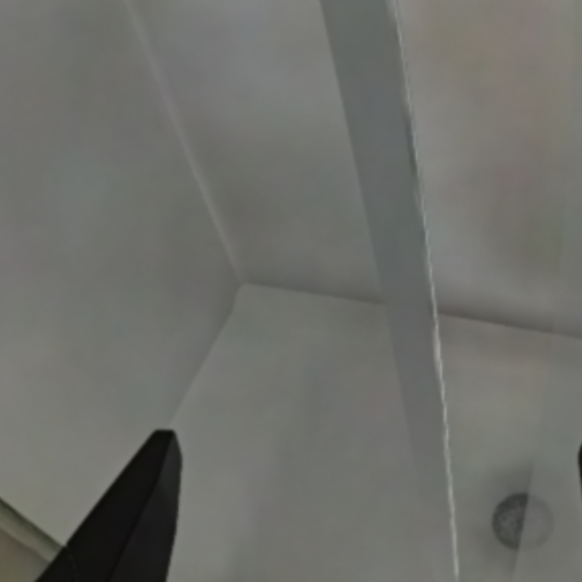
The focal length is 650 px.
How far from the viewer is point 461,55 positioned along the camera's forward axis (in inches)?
35.70

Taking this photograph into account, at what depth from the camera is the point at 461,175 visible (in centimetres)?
107.8

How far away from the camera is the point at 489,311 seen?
4.279 feet

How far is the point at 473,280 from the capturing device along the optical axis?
49.53 inches

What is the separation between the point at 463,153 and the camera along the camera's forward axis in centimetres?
104.1

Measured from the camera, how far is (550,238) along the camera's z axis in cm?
109.3

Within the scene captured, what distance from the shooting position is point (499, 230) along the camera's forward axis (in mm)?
1131

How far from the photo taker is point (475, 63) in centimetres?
90.7

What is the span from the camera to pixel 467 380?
1.29 metres
